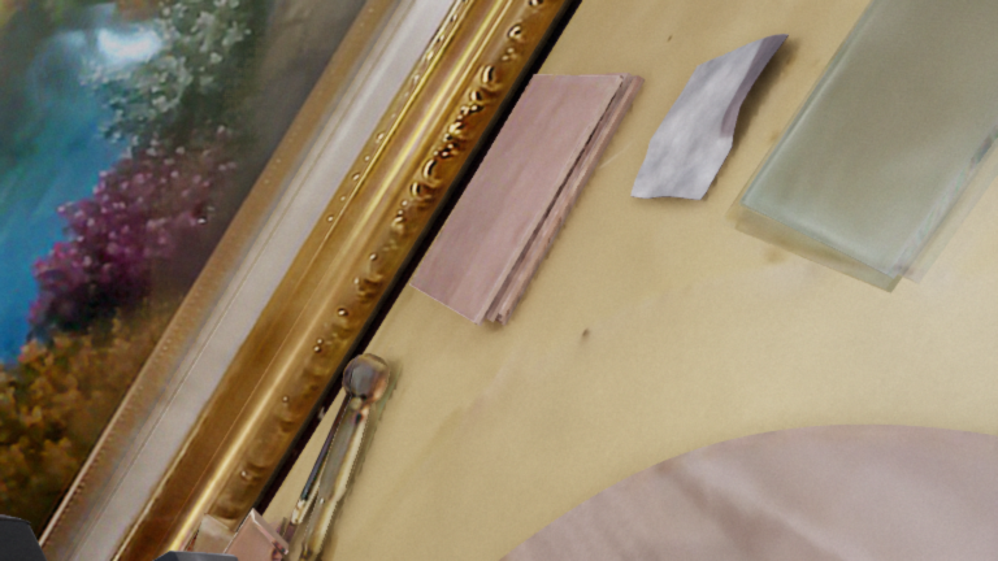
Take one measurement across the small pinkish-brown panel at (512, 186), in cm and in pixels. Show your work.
Actual span ≈ 17.6 cm
Endpoints: (443, 304), (578, 75)
Apparent span = √((578 - 443)² + (304 - 75)²) = 266 px
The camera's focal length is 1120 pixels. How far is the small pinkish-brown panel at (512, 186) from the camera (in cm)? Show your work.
Distance from the camera = focal length × actual span / apparent span = 1120 × 17.6 / 266 = 74.1 cm
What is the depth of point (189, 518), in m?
0.858
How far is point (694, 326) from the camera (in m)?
0.533
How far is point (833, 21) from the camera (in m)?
0.566
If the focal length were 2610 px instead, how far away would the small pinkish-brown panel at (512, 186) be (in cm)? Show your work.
Distance from the camera = focal length × actual span / apparent span = 2610 × 17.6 / 266 = 172.7 cm
